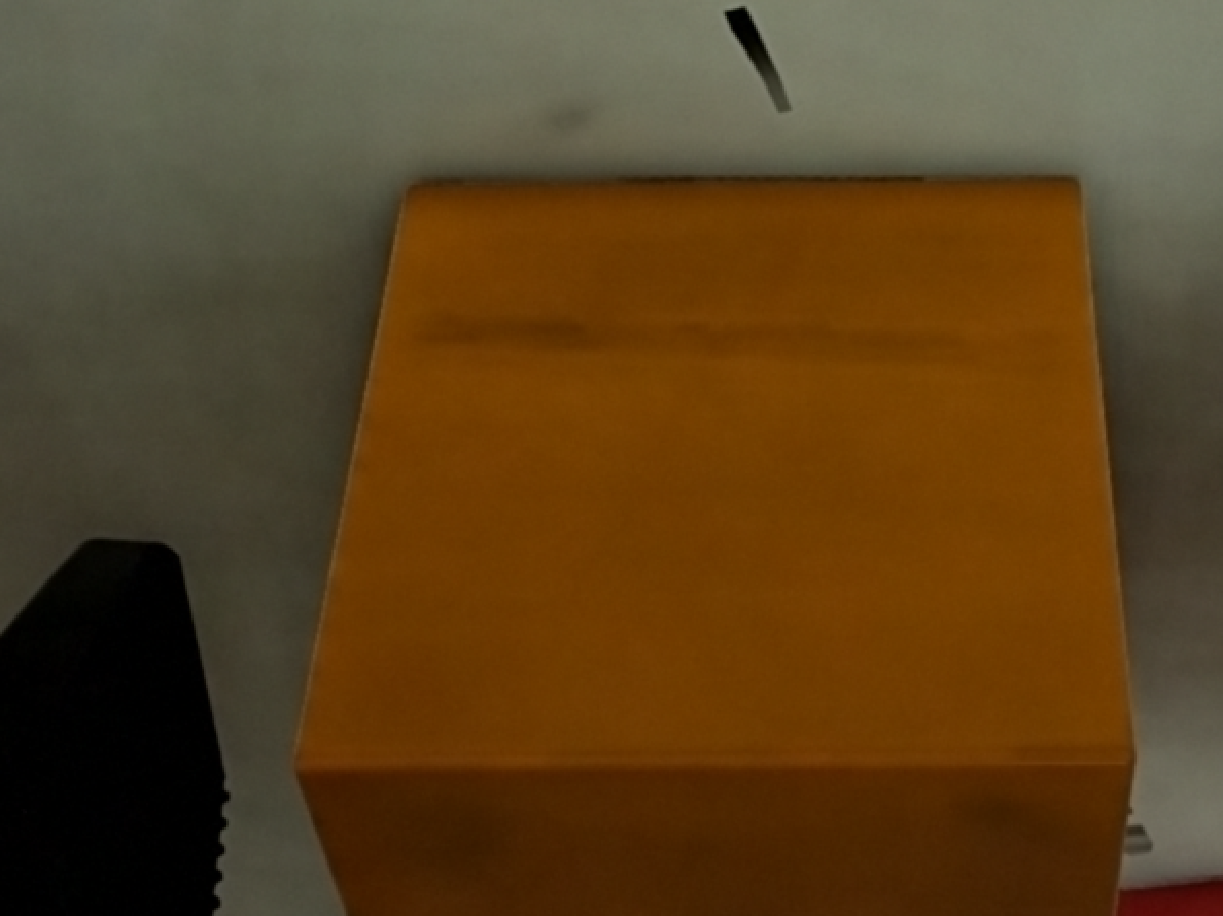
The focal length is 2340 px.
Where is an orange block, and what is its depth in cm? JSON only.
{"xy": [781, 744], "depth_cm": 11.1}
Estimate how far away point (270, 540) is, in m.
0.164
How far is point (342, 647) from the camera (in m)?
0.116
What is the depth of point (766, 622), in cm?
11.6
